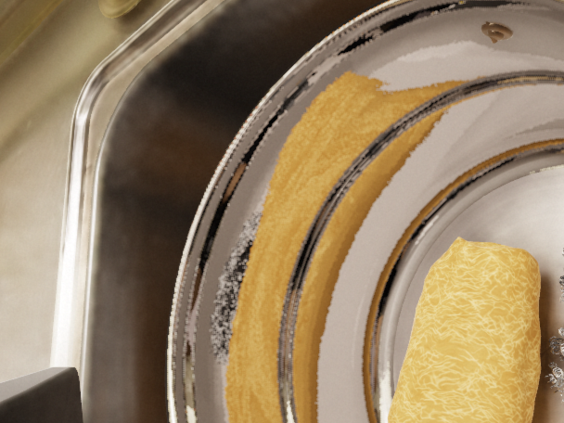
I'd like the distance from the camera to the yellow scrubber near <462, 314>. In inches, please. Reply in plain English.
16.9 in from the camera.

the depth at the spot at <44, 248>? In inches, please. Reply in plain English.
About 19.1 in.

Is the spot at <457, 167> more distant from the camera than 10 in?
yes

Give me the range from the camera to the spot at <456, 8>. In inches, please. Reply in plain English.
14.2 in or so.

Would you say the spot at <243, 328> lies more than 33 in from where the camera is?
no

